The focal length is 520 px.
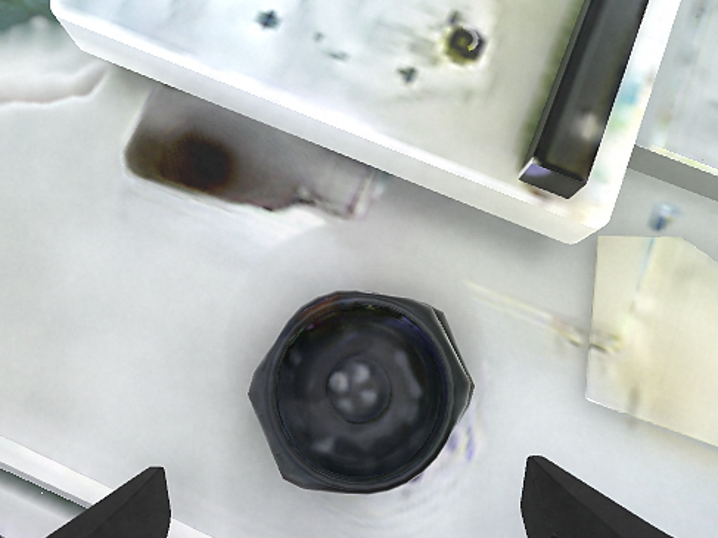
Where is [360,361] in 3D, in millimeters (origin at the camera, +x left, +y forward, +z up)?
(0, 140, -25)

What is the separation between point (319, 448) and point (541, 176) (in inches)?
3.38

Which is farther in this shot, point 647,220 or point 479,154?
point 647,220

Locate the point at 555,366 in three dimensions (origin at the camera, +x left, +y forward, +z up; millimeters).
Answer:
(-58, 156, -29)

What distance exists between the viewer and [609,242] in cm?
16.3

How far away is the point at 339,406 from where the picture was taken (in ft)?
0.447

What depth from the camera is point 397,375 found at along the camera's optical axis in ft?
0.461

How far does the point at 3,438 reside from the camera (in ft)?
0.494

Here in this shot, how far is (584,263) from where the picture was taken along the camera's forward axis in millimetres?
164

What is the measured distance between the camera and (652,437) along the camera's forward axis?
0.153m

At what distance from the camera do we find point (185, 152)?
0.169 meters

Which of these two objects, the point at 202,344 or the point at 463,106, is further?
the point at 202,344

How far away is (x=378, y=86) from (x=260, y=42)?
0.107 ft

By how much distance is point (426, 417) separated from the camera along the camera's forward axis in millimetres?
137

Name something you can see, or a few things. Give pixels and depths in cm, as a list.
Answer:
- round black housing (359, 378): 13.8 cm

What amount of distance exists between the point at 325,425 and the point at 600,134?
0.097 meters

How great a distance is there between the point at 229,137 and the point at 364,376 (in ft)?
0.295

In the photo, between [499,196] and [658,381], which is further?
[658,381]
